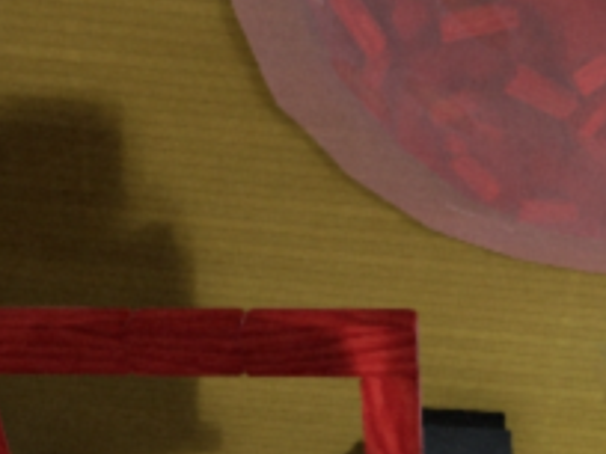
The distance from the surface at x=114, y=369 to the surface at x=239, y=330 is 2 cm.
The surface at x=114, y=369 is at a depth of 13 cm.
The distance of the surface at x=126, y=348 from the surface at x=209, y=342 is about 1 cm.
